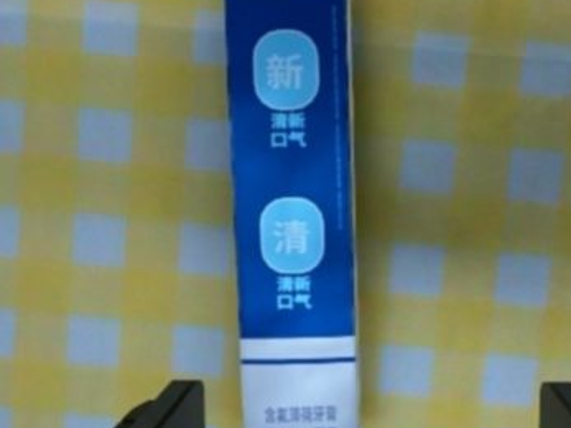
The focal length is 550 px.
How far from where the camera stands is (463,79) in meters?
0.263

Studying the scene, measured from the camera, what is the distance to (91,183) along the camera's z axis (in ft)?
0.985

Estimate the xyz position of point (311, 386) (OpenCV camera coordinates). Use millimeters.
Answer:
(13, 78, 249)

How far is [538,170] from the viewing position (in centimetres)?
26.2

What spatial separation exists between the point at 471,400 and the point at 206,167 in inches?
7.33

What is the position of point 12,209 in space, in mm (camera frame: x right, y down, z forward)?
(-139, -2, 309)

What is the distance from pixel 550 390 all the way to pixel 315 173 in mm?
140

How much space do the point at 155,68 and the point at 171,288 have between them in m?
0.114

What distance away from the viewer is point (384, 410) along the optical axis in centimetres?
29.0

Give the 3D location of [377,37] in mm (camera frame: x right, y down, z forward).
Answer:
(47, -89, 268)

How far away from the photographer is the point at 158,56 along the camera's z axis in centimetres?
28.7

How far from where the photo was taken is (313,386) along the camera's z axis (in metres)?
0.249

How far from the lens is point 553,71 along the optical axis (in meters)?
0.255

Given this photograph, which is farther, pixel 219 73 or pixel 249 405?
pixel 219 73

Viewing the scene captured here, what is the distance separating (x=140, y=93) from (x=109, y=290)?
0.343ft

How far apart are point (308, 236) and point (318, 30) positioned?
8.9 centimetres

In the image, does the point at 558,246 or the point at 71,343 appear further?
the point at 71,343

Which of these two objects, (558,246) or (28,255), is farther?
(28,255)

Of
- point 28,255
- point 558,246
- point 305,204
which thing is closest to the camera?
point 305,204

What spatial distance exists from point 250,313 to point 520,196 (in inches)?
5.74

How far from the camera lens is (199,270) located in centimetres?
29.7

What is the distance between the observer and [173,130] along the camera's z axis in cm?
29.0

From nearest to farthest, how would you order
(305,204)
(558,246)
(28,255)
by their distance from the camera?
(305,204), (558,246), (28,255)
